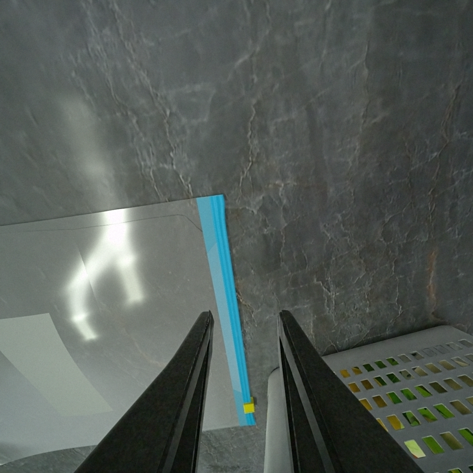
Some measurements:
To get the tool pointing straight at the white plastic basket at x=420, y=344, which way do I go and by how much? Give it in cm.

16.1 cm to the right; 8.3 cm down

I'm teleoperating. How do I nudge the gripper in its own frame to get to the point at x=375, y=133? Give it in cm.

8.5 cm to the right; 8.2 cm up; 7.8 cm forward

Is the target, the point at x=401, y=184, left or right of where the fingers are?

right

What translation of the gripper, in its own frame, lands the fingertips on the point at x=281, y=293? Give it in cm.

3.4 cm to the right; 3.7 cm down; 5.6 cm forward

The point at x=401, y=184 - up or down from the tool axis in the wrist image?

up

